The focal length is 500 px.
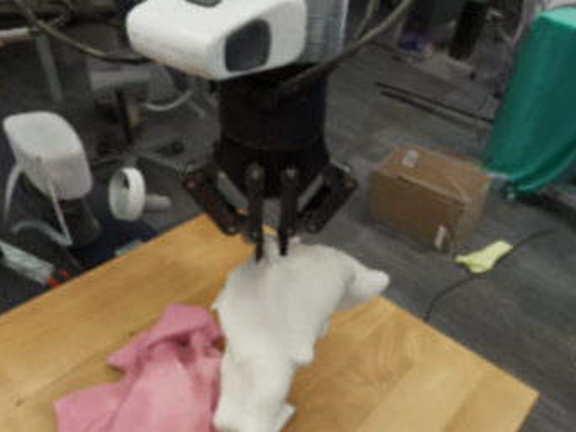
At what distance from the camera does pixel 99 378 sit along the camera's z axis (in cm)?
60.0

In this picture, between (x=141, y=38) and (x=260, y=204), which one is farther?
(x=260, y=204)

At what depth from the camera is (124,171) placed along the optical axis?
35.47 inches

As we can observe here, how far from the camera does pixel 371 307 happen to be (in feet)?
2.344

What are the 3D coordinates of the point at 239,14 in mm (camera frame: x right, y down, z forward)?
(-22, -98, 271)

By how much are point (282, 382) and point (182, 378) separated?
0.643ft

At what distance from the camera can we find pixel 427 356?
64.1 centimetres

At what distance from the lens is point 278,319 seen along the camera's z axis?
15.68 inches

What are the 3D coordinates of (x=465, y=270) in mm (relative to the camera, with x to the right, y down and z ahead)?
(798, 249, 2158)

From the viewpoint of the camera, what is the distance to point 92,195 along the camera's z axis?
1.077 m

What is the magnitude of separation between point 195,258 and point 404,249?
1621 millimetres

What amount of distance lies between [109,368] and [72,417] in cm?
8.1

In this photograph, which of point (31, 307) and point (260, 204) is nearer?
point (260, 204)

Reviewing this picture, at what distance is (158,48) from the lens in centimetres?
27.7

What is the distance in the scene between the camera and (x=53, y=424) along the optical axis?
0.549 metres

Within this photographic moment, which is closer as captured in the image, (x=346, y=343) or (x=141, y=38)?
(x=141, y=38)

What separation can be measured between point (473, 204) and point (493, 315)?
1.727ft
